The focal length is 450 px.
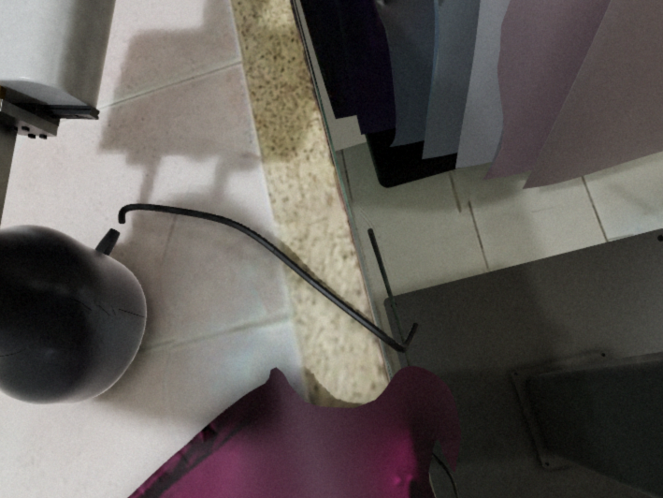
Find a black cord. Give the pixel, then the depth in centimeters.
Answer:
[185,211], 37.4 centimeters

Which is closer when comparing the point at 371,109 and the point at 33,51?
the point at 33,51

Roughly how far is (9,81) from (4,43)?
0.019m

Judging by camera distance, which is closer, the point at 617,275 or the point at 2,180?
the point at 2,180

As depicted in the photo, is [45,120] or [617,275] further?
[617,275]

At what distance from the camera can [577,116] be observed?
814 mm

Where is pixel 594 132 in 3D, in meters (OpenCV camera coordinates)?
(0.487, -0.216, 0.871)

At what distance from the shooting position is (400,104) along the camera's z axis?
3.297ft

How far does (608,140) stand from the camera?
917mm

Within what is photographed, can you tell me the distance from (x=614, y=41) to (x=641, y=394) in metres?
0.489

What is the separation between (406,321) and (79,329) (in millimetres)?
736

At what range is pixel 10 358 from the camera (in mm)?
275

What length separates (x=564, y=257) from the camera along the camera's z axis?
93.1 cm

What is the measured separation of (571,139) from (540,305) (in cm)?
32.3

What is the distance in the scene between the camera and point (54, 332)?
275 millimetres

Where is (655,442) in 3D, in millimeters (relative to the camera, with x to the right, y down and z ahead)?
(309, 185, 444)

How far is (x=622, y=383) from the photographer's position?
478 mm

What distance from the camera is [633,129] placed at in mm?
899
